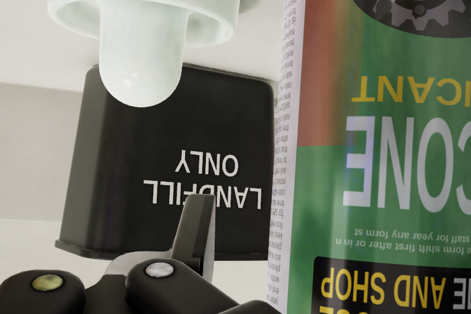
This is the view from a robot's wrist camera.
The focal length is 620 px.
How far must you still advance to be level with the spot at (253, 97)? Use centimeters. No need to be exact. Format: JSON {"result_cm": 39}
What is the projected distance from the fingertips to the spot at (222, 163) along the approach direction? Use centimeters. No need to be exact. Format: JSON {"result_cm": 35}
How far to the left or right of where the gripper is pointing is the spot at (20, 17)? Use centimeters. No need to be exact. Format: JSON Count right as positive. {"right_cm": -20}
